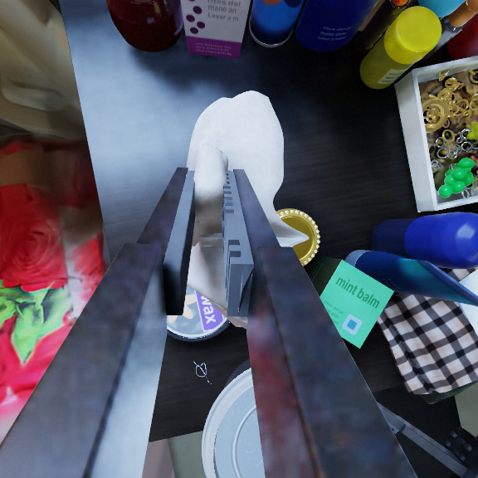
To line up with the blue squeeze tube at (425, 278), the gripper must shift right.
The approach-axis offset between the TCP and the blue squeeze tube at (425, 278) is 0.055 m.
Looking through the wrist camera, the vertical separation between the gripper's forward line and the blue squeeze tube at (425, 278) is 0.084 m down.
